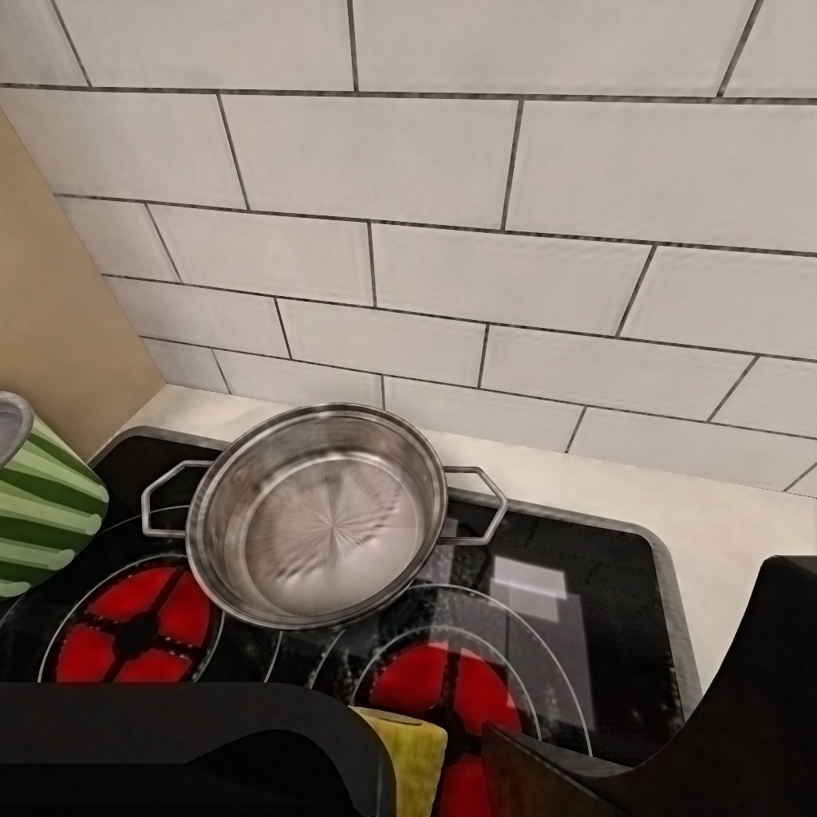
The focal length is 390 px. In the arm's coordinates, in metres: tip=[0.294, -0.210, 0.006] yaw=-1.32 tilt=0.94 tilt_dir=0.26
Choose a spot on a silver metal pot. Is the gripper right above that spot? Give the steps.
Silver metal pot: pixel (316, 509)
Spot straight below the gripper: (383, 743)
Offset right in the picture ≈ -0.034 m
Offset up in the picture ≈ 0.081 m
Picture right, in the arm's axes = (cos(yaw), sin(yaw)) = (cos(-1.32), sin(-1.32)) = (0.248, -0.969)
Picture up, in the arm's axes = (-sin(yaw), cos(yaw)) = (0.969, 0.248)
Move = offset right × picture right + offset up × picture up = -0.034 × (0.248, -0.969) + 0.081 × (0.969, 0.248) = (0.070, 0.053) m
Target = tip + move = (0.294, -0.210) + (0.070, 0.053) = (0.364, -0.157) m
Distance to move = √(0.070² + 0.053²) = 0.088 m
Lined up (within 0.02 m)? 0.088 ≥ 0.02, so no
